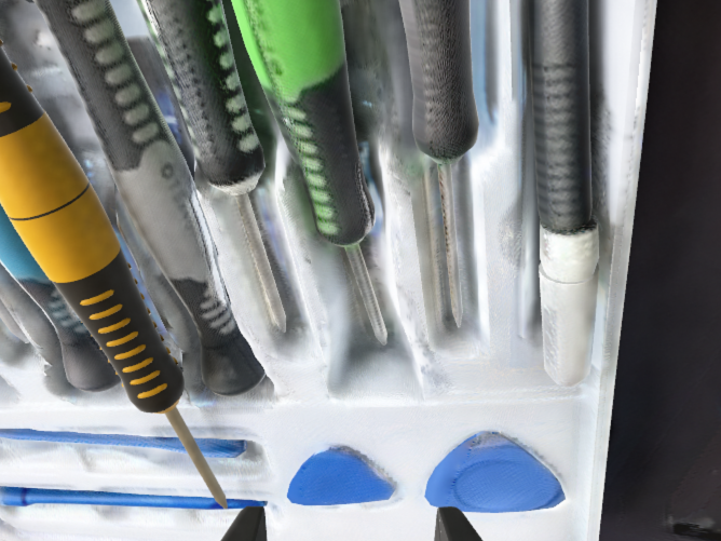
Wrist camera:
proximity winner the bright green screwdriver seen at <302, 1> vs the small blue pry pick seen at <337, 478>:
the bright green screwdriver
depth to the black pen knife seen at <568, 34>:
8.9 cm
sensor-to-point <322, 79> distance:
9.3 cm
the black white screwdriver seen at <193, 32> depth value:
9.5 cm
